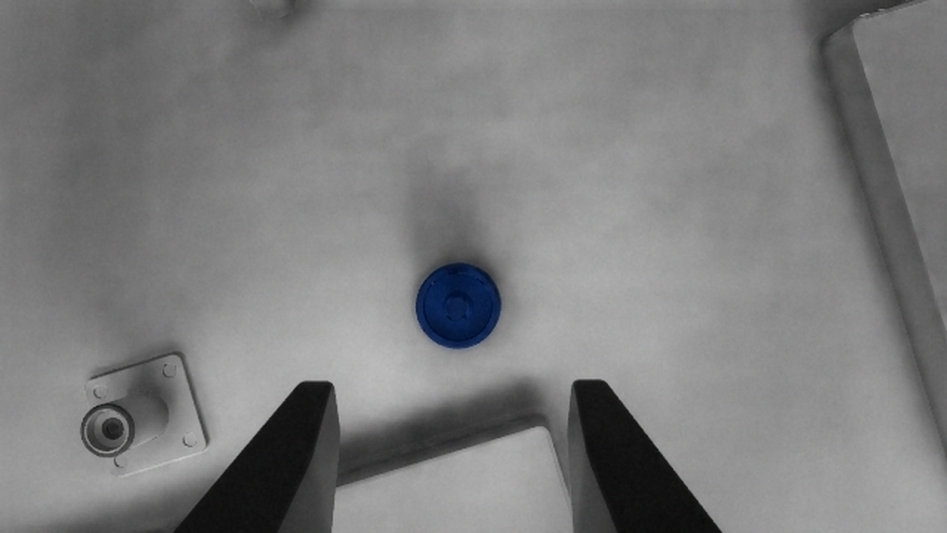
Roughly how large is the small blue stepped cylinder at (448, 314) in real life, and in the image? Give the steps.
True size ≈ 1.3 cm
Edges: (427, 336), (488, 275)
Apparent size = √((488 - 427)² + (336 - 275)²) = 86 px
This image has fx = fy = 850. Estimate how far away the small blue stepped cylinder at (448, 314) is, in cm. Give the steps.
Depth = focal length × true size / apparent size = 850 × 1.3 / 86 = 12.8 cm
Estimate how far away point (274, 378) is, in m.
0.15
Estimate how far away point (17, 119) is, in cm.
14.8
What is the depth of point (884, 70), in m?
0.13
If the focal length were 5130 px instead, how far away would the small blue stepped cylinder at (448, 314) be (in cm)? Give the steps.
Depth = focal length × true size / apparent size = 5130 × 1.3 / 86 = 77.5 cm
